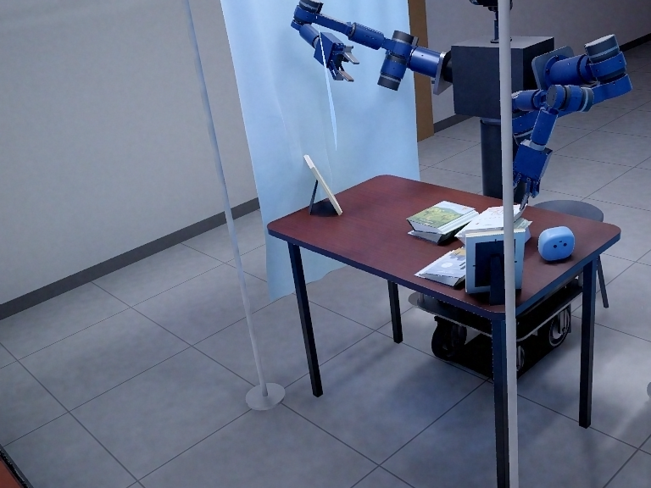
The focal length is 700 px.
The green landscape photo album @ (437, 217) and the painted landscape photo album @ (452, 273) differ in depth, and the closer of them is the painted landscape photo album.
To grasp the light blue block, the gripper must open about 0.1 m.
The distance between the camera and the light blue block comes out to 1.9 m.
